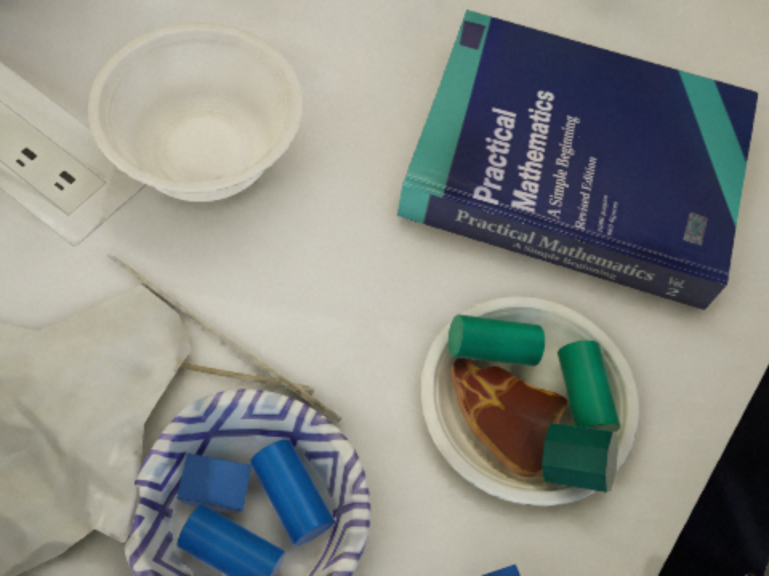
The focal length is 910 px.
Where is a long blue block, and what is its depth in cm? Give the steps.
Position in the image: (289, 472)
Edge pixels: (267, 445), (316, 537)
Size in the image = √((316 − 267)² + (537 − 445)²) = 104 px
True size ≈ 6.5 cm
Distance = focal length × true size ÷ size in the image = 910 × 6.5 ÷ 104 = 56.9 cm
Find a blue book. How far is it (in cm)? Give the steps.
Position in the image: (497, 120)
Edge pixels: (431, 109), (739, 203)
Size in the image = √((739 − 431)² + (203 − 109)²) = 322 px
True size ≈ 23.6 cm
Distance = focal length × true size ÷ size in the image = 910 × 23.6 ÷ 322 = 66.7 cm
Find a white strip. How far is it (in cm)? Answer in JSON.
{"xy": [58, 143], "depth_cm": 70.9}
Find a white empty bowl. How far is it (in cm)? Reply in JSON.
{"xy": [233, 125], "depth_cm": 72.2}
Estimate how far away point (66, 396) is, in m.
0.60
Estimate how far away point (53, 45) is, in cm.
75.6
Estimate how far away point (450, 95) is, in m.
0.70
